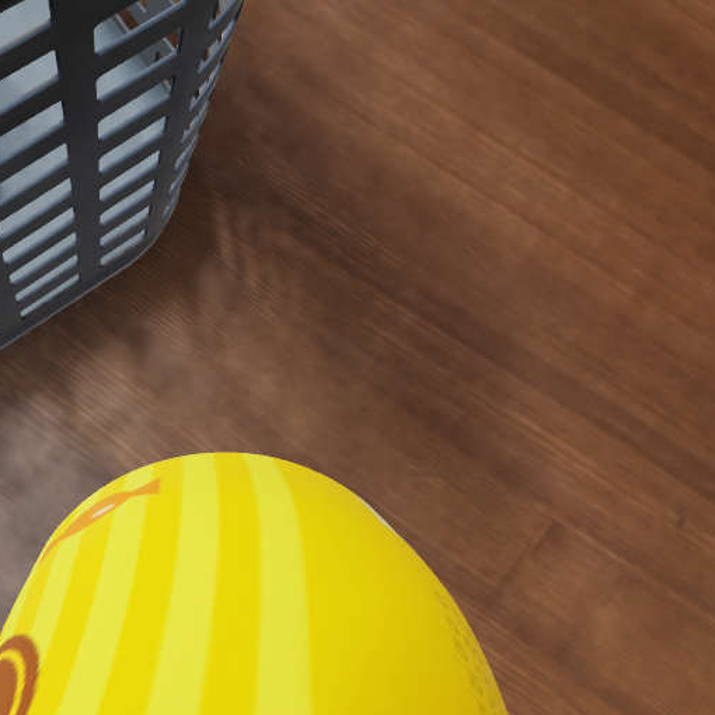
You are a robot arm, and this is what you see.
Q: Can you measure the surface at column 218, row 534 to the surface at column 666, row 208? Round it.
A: approx 17 in
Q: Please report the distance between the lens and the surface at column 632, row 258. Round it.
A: Around 19 in.
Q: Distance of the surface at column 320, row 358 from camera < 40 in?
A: yes
